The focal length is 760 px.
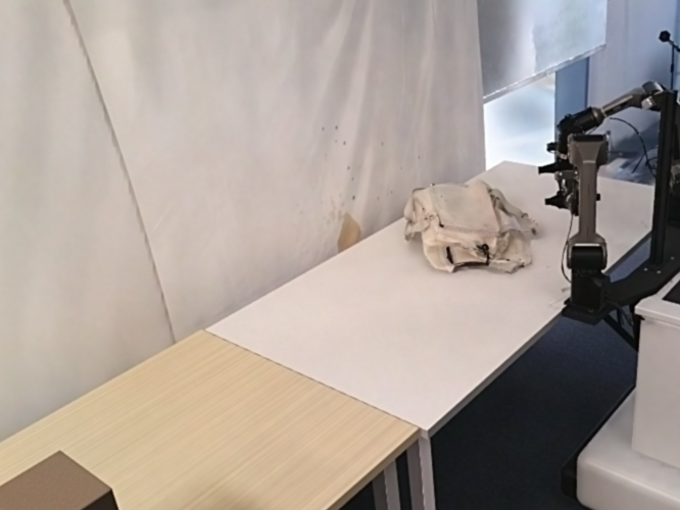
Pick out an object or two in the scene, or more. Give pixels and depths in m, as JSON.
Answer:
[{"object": "cream bag", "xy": [456, 236], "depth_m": 2.168}]

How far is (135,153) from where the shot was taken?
6.021ft

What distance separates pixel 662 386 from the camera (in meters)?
1.990

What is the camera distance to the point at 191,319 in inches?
81.57

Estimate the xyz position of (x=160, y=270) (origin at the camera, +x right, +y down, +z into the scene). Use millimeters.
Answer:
(-449, 40, 1963)

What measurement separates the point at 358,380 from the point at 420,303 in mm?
372

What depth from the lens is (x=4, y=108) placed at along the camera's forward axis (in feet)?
5.298

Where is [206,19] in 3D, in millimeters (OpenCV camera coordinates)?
(-321, -572, 1891)

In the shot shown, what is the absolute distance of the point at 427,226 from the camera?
2.221 metres

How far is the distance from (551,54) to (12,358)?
2.978 metres

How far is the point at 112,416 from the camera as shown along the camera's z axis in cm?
176.1

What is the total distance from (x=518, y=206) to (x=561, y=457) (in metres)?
0.858

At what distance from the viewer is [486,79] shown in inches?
134.13

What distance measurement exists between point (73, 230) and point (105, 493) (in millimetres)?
819

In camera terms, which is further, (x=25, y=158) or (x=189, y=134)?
(x=189, y=134)

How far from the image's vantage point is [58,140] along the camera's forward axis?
171.6 cm

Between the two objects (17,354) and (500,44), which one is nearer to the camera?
(17,354)

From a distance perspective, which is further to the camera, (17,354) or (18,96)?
(17,354)
